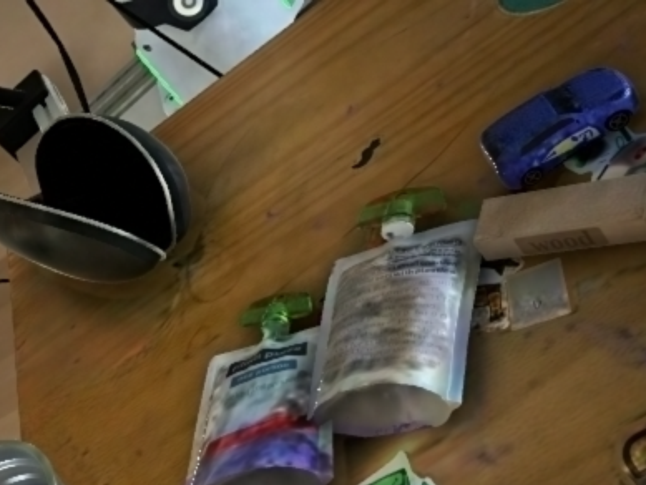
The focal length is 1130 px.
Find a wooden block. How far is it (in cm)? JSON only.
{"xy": [562, 228], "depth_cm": 47.6}
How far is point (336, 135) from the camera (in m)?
0.636
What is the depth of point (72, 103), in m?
1.451
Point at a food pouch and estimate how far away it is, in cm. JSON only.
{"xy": [241, 432], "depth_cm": 51.2}
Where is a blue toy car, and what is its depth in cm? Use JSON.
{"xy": [513, 148], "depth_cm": 50.8}
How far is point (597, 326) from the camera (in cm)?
45.6
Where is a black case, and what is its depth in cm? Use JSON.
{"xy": [88, 185], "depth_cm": 76.8}
